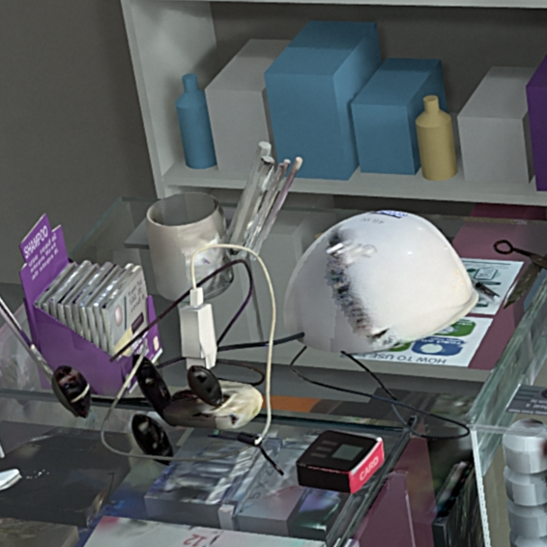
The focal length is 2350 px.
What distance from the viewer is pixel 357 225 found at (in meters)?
2.708

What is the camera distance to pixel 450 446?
2.704 m

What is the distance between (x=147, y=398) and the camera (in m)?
2.588

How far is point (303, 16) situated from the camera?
4600 mm

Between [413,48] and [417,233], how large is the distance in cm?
188.7

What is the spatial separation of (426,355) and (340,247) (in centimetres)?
16.1

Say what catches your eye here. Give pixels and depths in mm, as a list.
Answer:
- white uv nail lamp [364, 289]: 2648 mm
- leaflet [465, 331]: 2666 mm
- card reader box [331, 468]: 2414 mm

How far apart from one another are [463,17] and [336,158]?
14.88 inches

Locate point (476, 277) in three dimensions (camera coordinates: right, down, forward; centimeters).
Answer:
(24.0, 0.5, 277.0)

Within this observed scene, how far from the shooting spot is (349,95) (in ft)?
14.335

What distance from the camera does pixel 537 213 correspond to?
14.757 ft

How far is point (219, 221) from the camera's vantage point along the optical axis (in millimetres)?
2793

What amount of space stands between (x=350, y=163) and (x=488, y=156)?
276 millimetres

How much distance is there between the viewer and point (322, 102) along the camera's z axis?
432.5cm

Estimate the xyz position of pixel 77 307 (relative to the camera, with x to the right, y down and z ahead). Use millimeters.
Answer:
(-218, 38, 2616)
